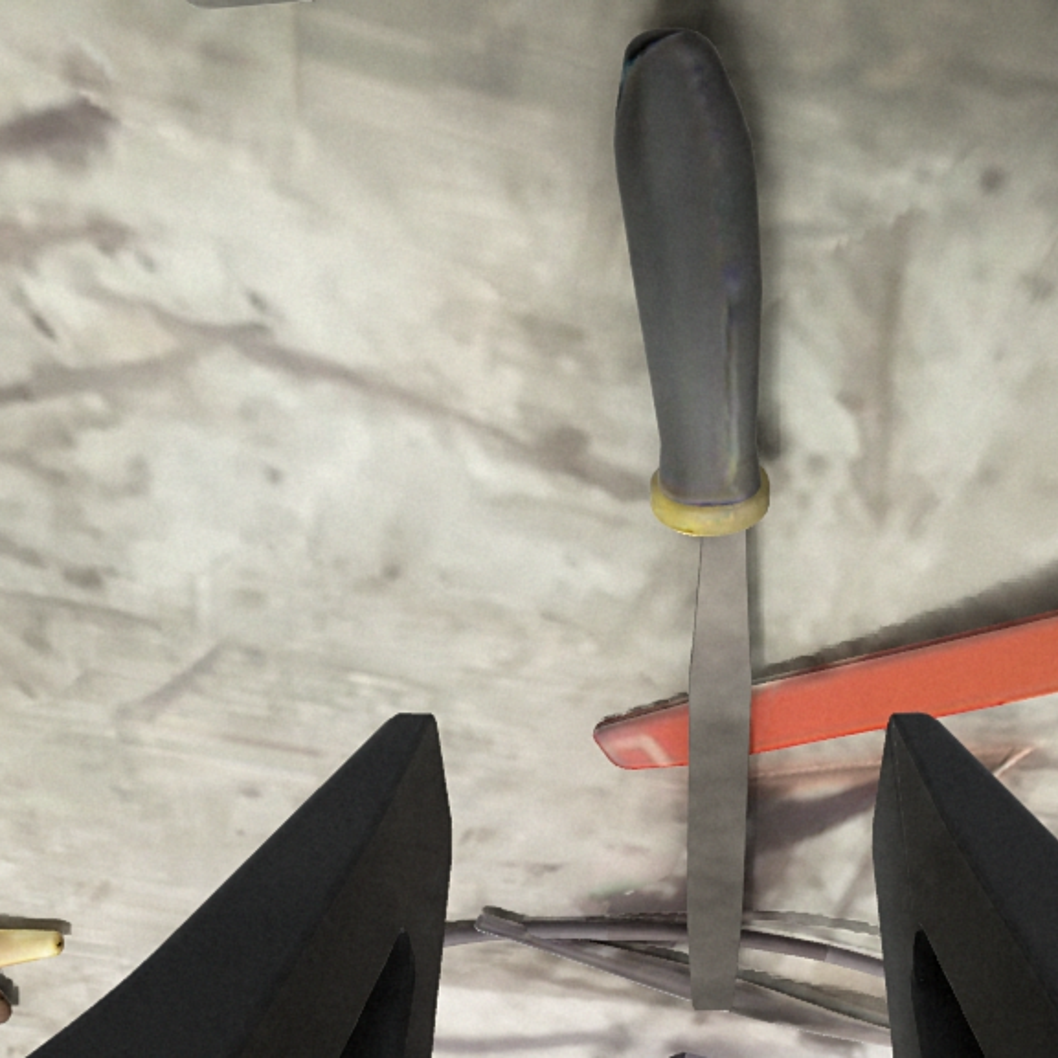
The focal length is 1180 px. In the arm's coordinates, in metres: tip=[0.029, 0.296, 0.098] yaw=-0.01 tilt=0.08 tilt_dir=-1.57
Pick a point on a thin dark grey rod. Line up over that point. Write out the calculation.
Thin dark grey rod: at (652, 970)
Spot straight below the gripper: (662, 393)
Error right in the image ≈ -0.002 m
Error up in the image ≈ -0.130 m
Image right, in the arm's axes = (cos(yaw), sin(yaw)) = (cos(-0.01), sin(-0.01)) = (1.000, -0.010)
Image up, in the arm's axes = (-sin(yaw), cos(yaw)) = (0.010, 1.000)
Move = error right × image right + error up × image up = -0.002 × (1.000, -0.010) + (-0.130) × (0.010, 1.000) = (-0.003, -0.130) m
New position = tip + move = (0.029, 0.296) + (-0.003, -0.130) = (0.026, 0.166) m
Distance to move = √((-0.003)² + (-0.130)²) = 0.130 m
Lined up before moving (within 0.02 m)? 0.130 ≥ 0.02, so no
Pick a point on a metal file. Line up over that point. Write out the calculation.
Metal file: at (684, 107)
Spot straight below the gripper: (662, 393)
Error right in the image ≈ 0.003 m
Error up in the image ≈ 0.032 m
Image right, in the arm's axes = (cos(yaw), sin(yaw)) = (cos(-0.01), sin(-0.01)) = (1.000, -0.010)
Image up, in the arm's axes = (-sin(yaw), cos(yaw)) = (0.010, 1.000)
Move = error right × image right + error up × image up = 0.003 × (1.000, -0.010) + 0.032 × (0.010, 1.000) = (0.003, 0.032) m
New position = tip + move = (0.029, 0.296) + (0.003, 0.032) = (0.032, 0.328) m
Distance to move = √(0.003² + 0.032²) = 0.032 m
Lined up before moving (within 0.02 m)? 0.032 ≥ 0.02, so no
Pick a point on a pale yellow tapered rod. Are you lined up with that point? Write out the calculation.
Pale yellow tapered rod: at (35, 943)
Spot straight below the gripper: (662, 393)
Error right in the image ≈ -0.112 m
Error up in the image ≈ -0.120 m
Image right, in the arm's axes = (cos(yaw), sin(yaw)) = (cos(-0.01), sin(-0.01)) = (1.000, -0.010)
Image up, in the arm's axes = (-sin(yaw), cos(yaw)) = (0.010, 1.000)
Move = error right × image right + error up × image up = -0.112 × (1.000, -0.010) + (-0.120) × (0.010, 1.000) = (-0.113, -0.119) m
New position = tip + move = (0.029, 0.296) + (-0.113, -0.119) = (-0.084, 0.177) m
Distance to move = √((-0.113)² + (-0.119)²) = 0.164 m
Lined up (within 0.02 m)? 0.164 ≥ 0.02, so no
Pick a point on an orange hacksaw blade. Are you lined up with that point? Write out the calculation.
Orange hacksaw blade: at (1057, 647)
Spot straight below the gripper: (662, 393)
Error right in the image ≈ 0.053 m
Error up in the image ≈ -0.041 m
Image right, in the arm's axes = (cos(yaw), sin(yaw)) = (cos(-0.01), sin(-0.01)) = (1.000, -0.010)
Image up, in the arm's axes = (-sin(yaw), cos(yaw)) = (0.010, 1.000)
Move = error right × image right + error up × image up = 0.053 × (1.000, -0.010) + (-0.041) × (0.010, 1.000) = (0.053, -0.042) m
New position = tip + move = (0.029, 0.296) + (0.053, -0.042) = (0.082, 0.254) m
Distance to move = √(0.053² + (-0.042)²) = 0.068 m
Lined up (within 0.02 m)? 0.068 ≥ 0.02, so no
